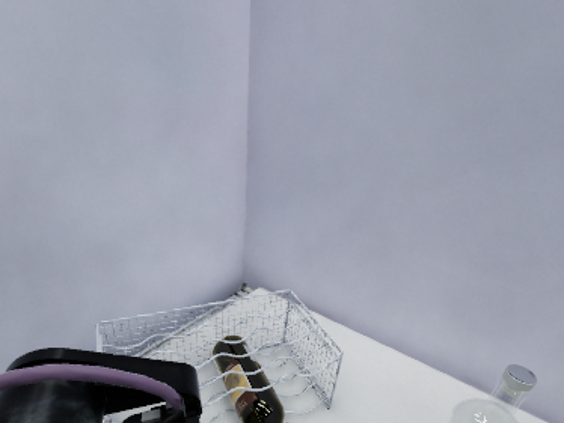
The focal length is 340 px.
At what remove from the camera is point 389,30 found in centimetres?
66.5

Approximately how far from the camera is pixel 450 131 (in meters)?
0.64

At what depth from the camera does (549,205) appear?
0.57 metres

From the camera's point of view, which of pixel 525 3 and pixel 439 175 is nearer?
pixel 525 3

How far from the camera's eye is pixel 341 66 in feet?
2.37

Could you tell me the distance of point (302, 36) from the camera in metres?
0.76

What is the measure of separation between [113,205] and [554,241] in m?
0.75

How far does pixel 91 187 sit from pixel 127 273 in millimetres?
184

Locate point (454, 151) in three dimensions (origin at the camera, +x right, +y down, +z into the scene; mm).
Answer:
(296, -82, 636)

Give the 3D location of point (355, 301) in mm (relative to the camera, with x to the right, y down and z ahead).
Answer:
(176, 241, 802)

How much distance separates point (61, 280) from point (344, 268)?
581 millimetres

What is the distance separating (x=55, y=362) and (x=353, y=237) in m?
0.66

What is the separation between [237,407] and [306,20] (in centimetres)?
71.9

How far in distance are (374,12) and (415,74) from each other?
126 mm

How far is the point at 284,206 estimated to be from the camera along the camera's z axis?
863mm

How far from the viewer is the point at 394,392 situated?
0.63 meters

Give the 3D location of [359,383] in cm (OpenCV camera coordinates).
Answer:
(16.0, 37.0, 64.5)

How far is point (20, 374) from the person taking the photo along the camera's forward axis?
0.14 meters

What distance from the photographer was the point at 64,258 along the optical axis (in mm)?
553
